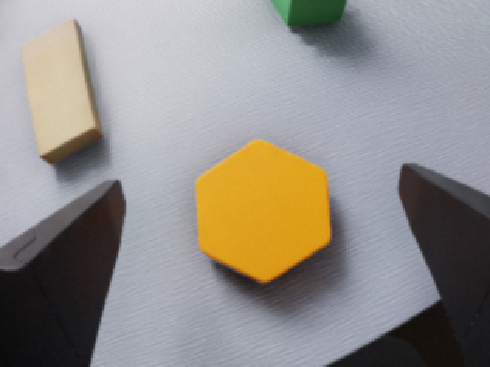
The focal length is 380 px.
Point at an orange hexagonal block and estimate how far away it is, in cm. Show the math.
Pixel: (267, 203)
Edges: (201, 251), (323, 170)
Size in the image = sqrt((323 - 201)^2 + (251 - 170)^2) = 146 px
True size: about 5.2 cm
Depth = focal length * true size / size in the image = 380 * 5.2 / 146 = 13.5 cm
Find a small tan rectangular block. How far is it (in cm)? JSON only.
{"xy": [62, 53], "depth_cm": 15.4}
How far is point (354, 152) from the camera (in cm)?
15.1
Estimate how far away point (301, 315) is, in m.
0.140
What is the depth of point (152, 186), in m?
0.151
